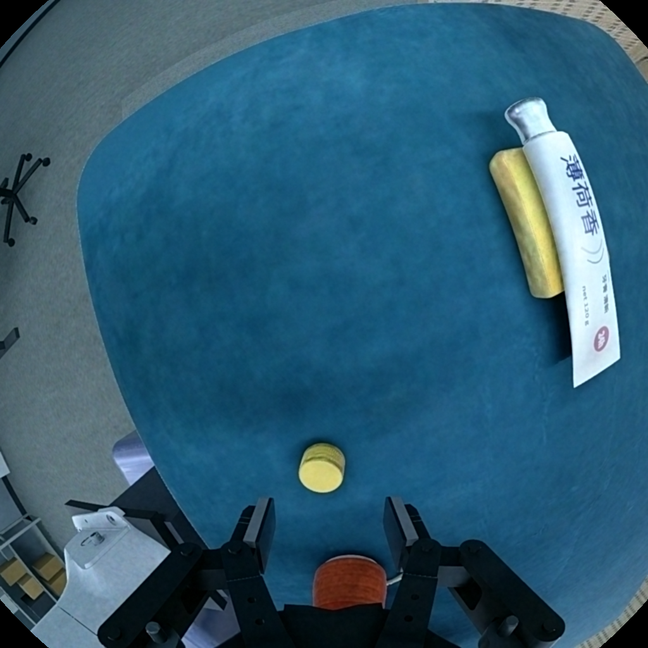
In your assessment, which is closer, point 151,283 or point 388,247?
point 388,247

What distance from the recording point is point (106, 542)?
193 mm

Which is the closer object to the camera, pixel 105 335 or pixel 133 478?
pixel 105 335

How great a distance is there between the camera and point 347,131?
0.169m

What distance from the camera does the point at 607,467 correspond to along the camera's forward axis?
17.1cm

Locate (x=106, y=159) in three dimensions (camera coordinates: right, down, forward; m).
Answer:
(-0.203, -0.154, 0.190)

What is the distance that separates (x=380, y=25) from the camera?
0.152m

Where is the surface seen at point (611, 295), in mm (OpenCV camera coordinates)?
(190, -19, 126)

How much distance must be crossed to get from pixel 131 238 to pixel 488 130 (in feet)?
0.939

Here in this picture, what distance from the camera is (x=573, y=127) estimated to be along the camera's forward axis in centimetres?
14.4

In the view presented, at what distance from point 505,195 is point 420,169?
0.196ft

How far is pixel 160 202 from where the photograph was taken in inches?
7.43

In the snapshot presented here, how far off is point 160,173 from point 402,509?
0.275 m

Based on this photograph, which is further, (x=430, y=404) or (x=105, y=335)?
(x=105, y=335)

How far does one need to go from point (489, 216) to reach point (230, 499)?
0.974ft

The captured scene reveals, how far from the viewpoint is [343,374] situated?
0.188m

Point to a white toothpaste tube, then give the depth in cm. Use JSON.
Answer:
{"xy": [566, 209], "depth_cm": 11.7}

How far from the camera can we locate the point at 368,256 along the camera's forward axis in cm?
17.8
